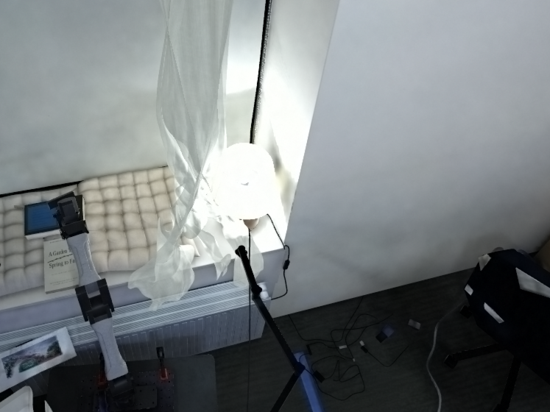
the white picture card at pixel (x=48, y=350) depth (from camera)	2.14 metres
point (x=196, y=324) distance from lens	2.36 metres
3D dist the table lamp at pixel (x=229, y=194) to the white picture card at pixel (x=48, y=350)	0.91 metres
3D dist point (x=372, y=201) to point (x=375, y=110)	0.55 metres
